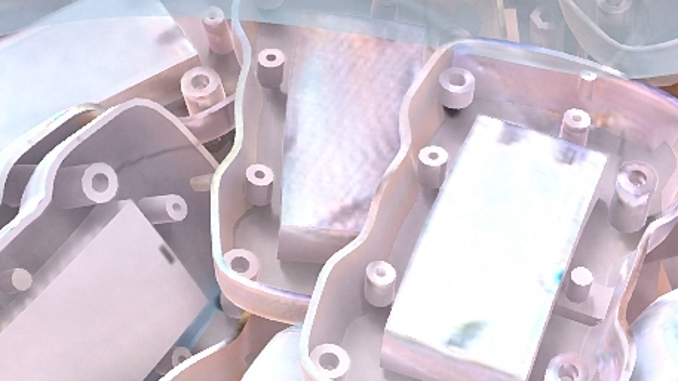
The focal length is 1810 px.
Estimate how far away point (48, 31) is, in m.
0.385
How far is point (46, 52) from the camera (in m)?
0.382
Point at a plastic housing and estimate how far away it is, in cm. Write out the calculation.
Location: (512, 229)
Edge pixels: (367, 216), (628, 301)
Apparent size = √((628 − 367)² + (301 − 216)²) = 274 px
Physical size ≈ 4.9 cm
Depth = focal length × physical size ÷ apparent size = 1810 × 4.9 ÷ 274 = 32.4 cm
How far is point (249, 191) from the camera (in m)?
0.349
